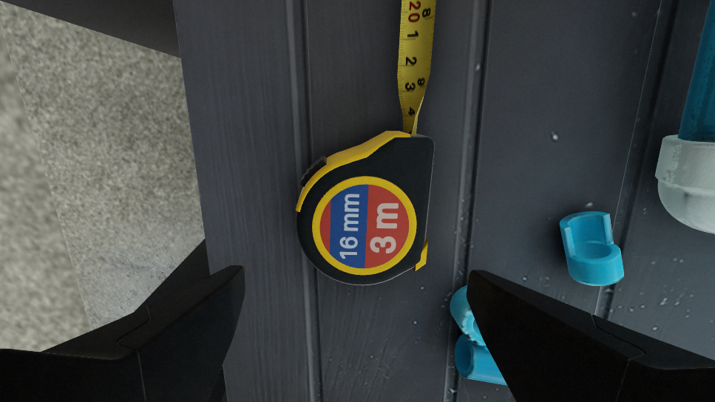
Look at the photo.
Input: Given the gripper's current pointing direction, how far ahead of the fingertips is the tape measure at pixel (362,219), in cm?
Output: About 2.9 cm.
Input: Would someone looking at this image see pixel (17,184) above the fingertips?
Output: Yes.
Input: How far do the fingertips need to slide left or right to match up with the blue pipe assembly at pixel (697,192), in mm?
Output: Close to 140 mm right.
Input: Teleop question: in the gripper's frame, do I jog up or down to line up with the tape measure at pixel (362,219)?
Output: It's up in the gripper's frame.
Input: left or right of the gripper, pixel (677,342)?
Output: Right, judging by the image.
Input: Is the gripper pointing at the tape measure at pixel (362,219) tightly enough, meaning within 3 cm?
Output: yes
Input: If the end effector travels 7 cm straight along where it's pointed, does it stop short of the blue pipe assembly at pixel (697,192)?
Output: no
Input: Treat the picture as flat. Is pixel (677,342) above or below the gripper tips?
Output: In the picture, pixel (677,342) is below the gripper tips.
